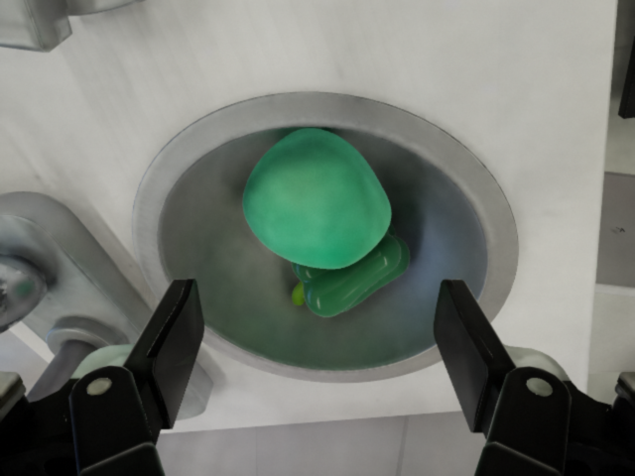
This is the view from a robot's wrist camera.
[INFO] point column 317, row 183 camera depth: 16.6 cm
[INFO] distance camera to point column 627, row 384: 7.8 cm
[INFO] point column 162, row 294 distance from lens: 20.1 cm
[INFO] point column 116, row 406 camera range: 7.7 cm
